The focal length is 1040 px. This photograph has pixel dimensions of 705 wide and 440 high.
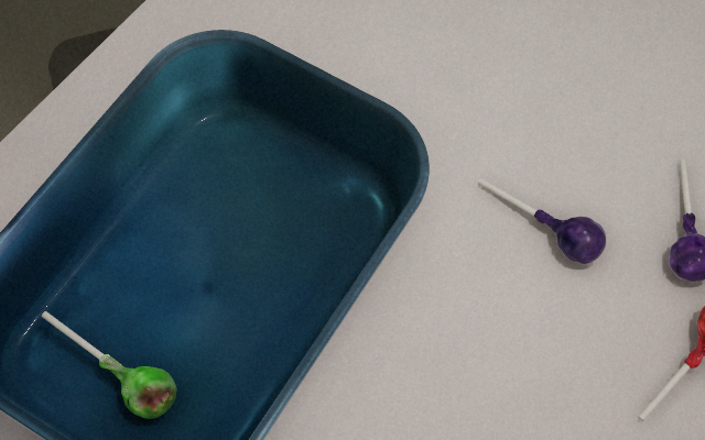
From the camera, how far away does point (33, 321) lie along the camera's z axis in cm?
56.5

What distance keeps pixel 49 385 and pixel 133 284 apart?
0.07m

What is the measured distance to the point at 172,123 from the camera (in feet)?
2.02

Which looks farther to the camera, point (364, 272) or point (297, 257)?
point (297, 257)

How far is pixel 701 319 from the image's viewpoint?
56.1 cm

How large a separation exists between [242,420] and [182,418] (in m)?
0.03

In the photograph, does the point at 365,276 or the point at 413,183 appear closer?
the point at 365,276

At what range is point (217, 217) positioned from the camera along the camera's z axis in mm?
599

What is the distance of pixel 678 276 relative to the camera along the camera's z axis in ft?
1.91

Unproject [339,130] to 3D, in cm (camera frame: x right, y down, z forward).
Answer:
(-0.7, -5.2, 59.9)

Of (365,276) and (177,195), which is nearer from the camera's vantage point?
(365,276)

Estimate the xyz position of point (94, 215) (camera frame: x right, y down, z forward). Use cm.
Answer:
(-14.5, -0.3, 58.3)

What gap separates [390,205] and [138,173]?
5.82 inches

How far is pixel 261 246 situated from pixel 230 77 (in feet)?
0.34

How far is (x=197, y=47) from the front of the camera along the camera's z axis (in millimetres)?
588

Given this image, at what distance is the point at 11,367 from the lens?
1.813 feet

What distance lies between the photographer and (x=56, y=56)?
1.32 m
